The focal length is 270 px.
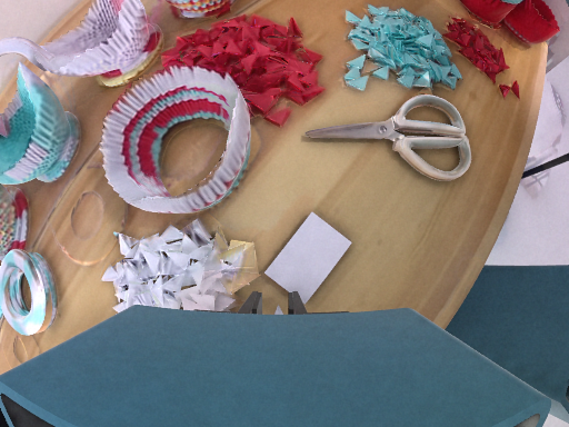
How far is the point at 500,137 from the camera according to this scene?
239 mm

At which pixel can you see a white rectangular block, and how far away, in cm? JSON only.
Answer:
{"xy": [313, 255], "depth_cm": 21.2}

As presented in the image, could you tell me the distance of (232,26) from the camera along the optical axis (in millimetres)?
247

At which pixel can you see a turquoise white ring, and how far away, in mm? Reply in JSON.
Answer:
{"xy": [15, 294], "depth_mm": 193}

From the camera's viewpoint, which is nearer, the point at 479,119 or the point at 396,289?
the point at 396,289

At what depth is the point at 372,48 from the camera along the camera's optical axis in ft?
0.799

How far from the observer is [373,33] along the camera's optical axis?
248 mm

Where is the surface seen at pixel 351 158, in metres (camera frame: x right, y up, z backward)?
(0.061, 0.050, -0.233)

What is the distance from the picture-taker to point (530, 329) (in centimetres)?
17.2

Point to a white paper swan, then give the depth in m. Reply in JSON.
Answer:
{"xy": [106, 32], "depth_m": 0.228}

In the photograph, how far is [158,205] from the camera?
17.7 cm

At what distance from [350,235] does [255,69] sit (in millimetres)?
183

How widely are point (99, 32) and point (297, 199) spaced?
32.1cm

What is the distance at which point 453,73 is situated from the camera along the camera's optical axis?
9.54 inches

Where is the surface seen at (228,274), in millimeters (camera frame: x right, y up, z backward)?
(-45, -49, -209)

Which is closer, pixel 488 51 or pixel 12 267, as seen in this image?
pixel 12 267

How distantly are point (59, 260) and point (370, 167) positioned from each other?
33.9cm

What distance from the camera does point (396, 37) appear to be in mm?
242

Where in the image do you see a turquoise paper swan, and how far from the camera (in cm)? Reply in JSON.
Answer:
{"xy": [40, 151], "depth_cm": 18.2}

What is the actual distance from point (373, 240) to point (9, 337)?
0.486m

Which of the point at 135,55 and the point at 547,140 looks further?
the point at 547,140
